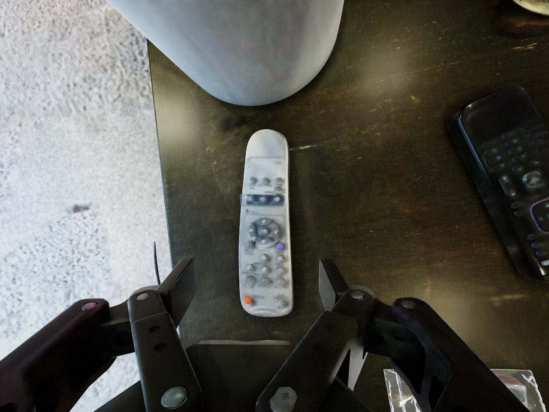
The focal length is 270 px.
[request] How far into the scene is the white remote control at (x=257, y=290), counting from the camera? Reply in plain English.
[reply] 238 millimetres.
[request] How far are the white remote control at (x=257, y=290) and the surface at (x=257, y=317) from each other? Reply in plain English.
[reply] Looks like 35 millimetres.
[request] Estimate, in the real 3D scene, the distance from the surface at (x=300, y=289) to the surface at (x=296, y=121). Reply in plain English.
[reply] That's roughly 159 millimetres.
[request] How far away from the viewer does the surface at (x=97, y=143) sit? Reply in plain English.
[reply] The depth is 727 millimetres.
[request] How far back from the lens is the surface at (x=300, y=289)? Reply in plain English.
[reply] That's 250 millimetres.
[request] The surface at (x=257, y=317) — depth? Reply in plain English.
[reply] About 254 millimetres.
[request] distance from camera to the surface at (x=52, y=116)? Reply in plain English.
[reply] 753 millimetres.
